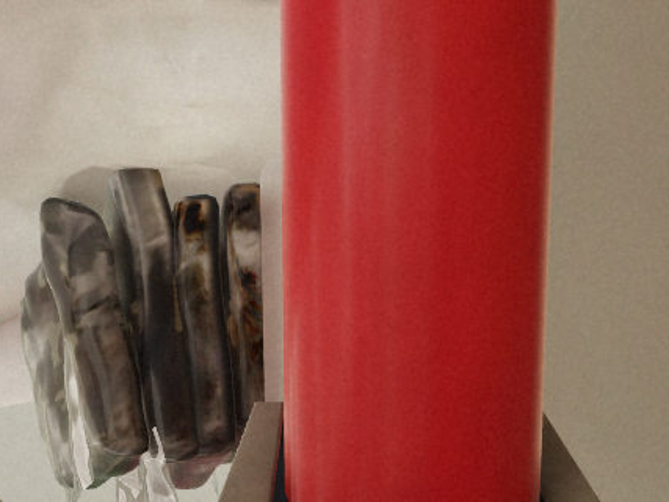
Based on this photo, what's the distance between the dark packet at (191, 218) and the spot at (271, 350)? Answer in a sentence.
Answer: It's about 17.2 cm.
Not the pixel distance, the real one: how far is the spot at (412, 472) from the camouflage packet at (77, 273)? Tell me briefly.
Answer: Around 60.6 cm, point to point.
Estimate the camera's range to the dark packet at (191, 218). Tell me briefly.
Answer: 69.6 cm.
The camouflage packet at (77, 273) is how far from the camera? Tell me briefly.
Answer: Depth: 67.4 cm.
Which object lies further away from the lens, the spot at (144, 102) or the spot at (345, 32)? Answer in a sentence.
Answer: That's the spot at (144, 102).
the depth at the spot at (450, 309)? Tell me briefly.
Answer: Looks like 9.5 cm.
